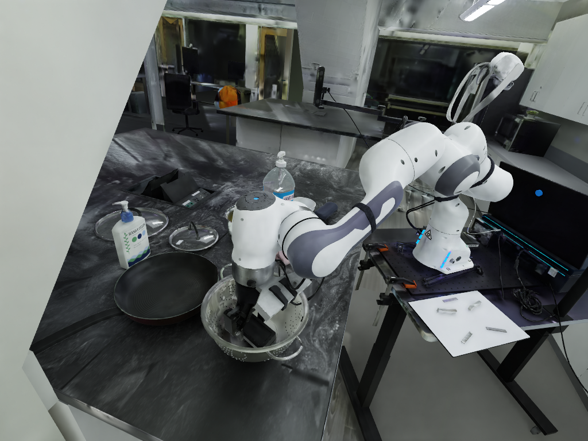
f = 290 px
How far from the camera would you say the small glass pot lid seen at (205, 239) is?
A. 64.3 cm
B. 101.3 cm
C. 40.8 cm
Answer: B.
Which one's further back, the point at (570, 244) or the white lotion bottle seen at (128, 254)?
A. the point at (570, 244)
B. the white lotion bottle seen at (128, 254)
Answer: A.
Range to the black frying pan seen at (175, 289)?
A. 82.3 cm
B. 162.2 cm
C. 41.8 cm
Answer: A.
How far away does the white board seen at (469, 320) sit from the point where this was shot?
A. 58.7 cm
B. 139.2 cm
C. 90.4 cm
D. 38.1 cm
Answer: C.
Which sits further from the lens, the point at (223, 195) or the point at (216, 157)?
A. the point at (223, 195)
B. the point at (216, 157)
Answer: B.
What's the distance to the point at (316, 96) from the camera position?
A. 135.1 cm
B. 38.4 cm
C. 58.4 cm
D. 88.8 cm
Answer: A.
